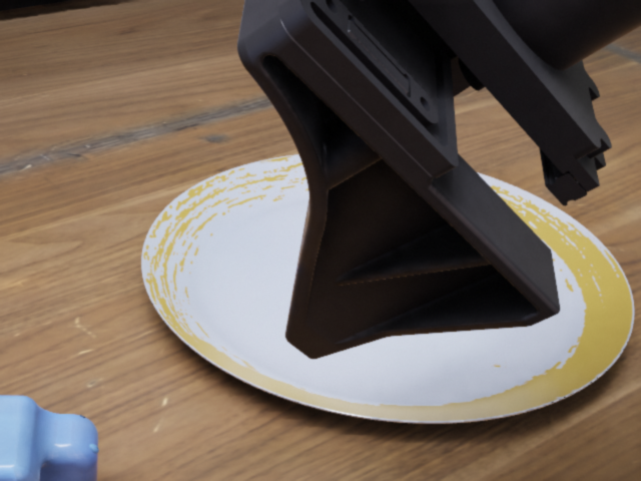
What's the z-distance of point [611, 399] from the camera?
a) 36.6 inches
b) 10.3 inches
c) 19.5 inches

c) 19.5 inches

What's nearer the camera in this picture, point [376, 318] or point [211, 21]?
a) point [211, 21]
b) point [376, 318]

b) point [376, 318]

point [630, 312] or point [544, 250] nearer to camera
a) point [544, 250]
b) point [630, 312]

a) point [544, 250]

